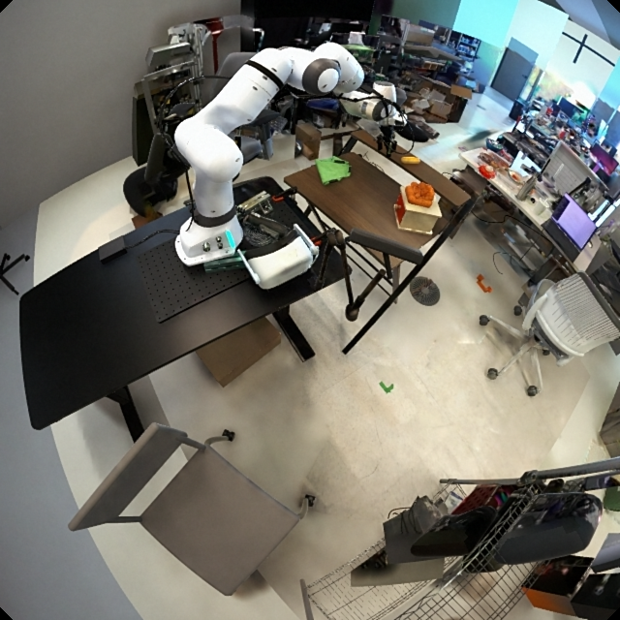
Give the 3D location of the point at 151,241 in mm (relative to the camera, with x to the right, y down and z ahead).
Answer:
(-587, -253, 969)

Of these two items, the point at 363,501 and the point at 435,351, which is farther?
the point at 435,351

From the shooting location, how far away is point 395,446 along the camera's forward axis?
137.7 cm

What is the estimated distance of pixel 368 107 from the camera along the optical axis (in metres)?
0.84

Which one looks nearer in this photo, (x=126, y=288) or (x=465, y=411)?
(x=126, y=288)

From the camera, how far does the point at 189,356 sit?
1.52 meters

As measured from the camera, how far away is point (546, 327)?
1.20 metres

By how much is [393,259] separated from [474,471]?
50.42 inches

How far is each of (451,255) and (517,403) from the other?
1.17m

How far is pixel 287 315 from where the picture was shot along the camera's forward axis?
1615 mm

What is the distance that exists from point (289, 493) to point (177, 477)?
24.16 inches

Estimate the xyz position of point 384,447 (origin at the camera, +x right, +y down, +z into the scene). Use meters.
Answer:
(0.380, 0.702, 1.373)

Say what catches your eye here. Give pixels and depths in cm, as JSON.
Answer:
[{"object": "green cloth", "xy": [332, 173], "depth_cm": 124.1}, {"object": "orange plush toy", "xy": [423, 194], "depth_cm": 99.4}, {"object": "light grey chair", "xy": [587, 323], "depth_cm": 99.4}, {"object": "white headset", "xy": [291, 261], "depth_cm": 78.7}, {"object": "white wooden box", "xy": [418, 218], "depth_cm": 105.1}]

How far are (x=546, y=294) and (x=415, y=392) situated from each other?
0.92m

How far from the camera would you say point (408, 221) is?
107.1 centimetres

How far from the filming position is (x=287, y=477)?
1.27 m

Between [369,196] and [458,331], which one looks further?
[458,331]

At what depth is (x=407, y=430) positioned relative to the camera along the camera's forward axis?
141.8 centimetres
